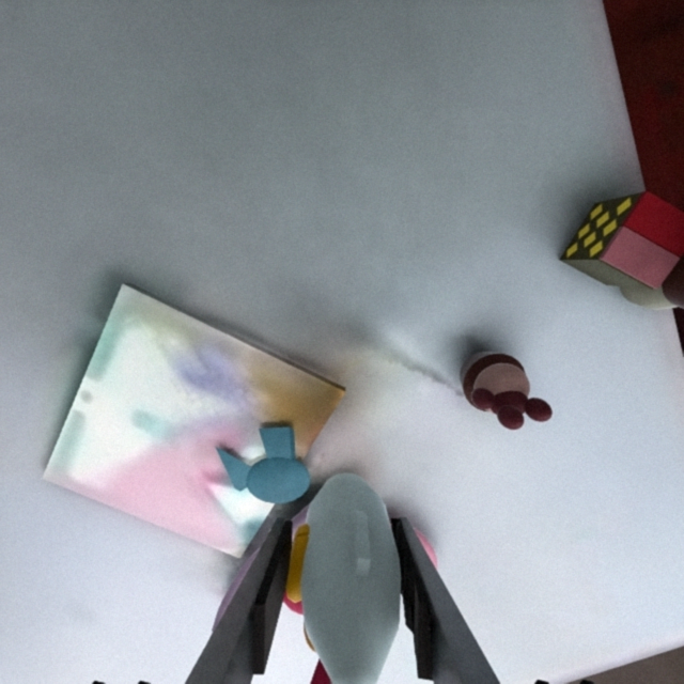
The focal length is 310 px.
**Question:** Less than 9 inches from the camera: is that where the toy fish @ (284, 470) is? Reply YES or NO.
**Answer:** YES

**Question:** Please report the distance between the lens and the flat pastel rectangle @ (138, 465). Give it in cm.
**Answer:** Roughly 18.1 centimetres from the viewpoint.

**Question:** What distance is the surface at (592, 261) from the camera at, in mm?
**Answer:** I'd say 137 millimetres.

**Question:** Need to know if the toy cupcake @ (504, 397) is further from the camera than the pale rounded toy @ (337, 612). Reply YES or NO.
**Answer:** YES

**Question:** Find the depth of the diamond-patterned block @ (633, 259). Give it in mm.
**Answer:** About 131 millimetres.

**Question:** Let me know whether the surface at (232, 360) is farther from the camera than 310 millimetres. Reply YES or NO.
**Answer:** NO

